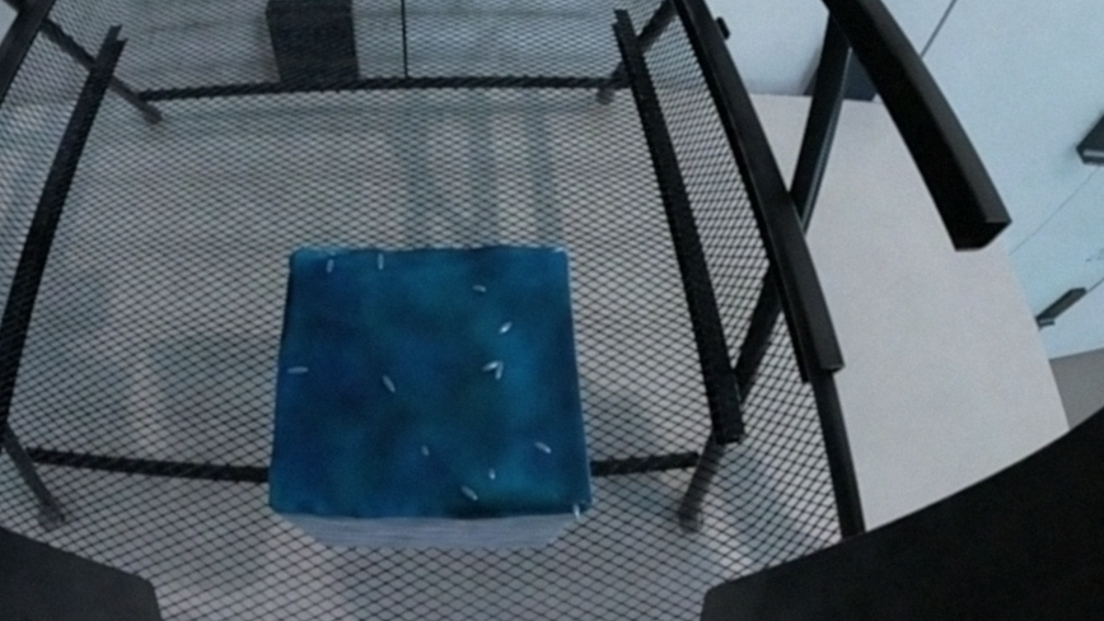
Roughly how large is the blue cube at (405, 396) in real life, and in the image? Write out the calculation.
True span ≈ 5.7 cm
Edges: (275, 399), (581, 392)
Span in the image = √((581 − 275)² + (399 − 392)²) = 306 px
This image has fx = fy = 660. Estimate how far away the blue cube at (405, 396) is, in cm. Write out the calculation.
Distance = focal length × true span / span in the image = 660 × 5.7 / 306 = 12.3 cm
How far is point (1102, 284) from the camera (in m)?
0.76
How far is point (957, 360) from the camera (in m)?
0.30
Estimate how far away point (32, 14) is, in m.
0.22
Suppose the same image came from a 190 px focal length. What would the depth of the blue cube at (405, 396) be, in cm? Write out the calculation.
Distance = focal length × true span / span in the image = 190 × 5.7 / 306 = 3.5 cm
